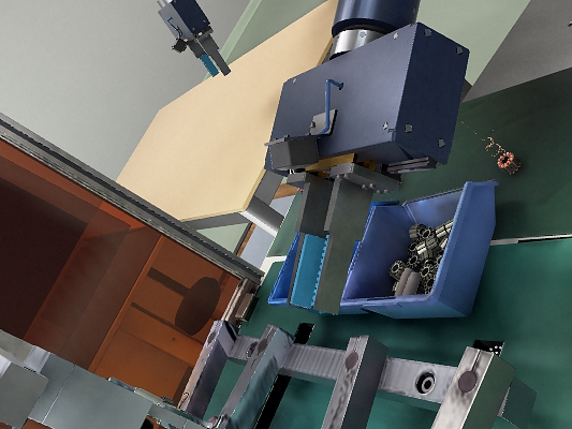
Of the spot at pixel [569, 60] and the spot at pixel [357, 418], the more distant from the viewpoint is the spot at pixel [569, 60].
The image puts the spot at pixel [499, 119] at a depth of 25.4 inches.
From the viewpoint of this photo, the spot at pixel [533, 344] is 18.1 inches away.
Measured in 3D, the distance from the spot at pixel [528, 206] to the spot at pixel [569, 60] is 27.9 inches.
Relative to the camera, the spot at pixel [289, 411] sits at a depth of 25.8 inches.
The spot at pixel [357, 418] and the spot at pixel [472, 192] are 8.4 inches apart.
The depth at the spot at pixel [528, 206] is 21.4 inches.
